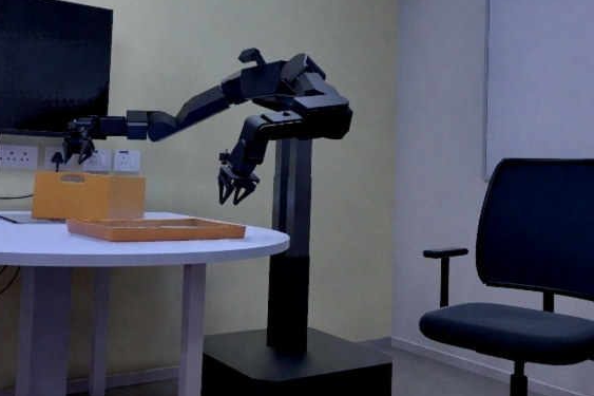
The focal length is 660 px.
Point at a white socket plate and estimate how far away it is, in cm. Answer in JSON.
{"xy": [125, 163], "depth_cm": 276.1}
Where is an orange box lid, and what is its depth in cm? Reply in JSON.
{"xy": [200, 231], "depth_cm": 167.4}
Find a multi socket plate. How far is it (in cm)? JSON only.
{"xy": [24, 159], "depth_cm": 254.2}
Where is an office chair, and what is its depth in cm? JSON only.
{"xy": [520, 195], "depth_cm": 234.1}
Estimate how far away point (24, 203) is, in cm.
254.8
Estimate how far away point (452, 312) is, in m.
2.111
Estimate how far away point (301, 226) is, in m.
2.384
